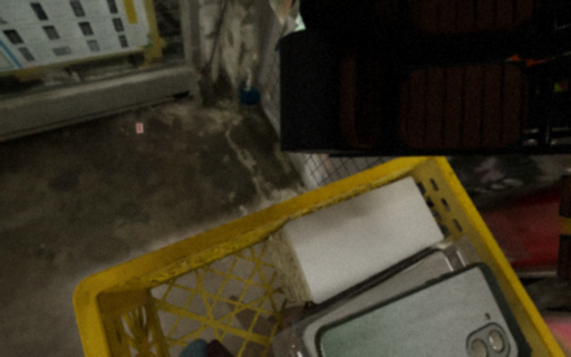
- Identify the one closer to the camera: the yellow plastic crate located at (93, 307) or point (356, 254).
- The yellow plastic crate located at (93, 307).
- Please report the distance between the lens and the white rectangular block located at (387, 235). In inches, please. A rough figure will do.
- 11 inches.
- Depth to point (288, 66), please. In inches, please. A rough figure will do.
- 2 inches.
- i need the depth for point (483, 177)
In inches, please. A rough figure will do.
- 13 inches.
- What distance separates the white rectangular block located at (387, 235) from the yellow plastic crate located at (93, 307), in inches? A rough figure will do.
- 10 inches.
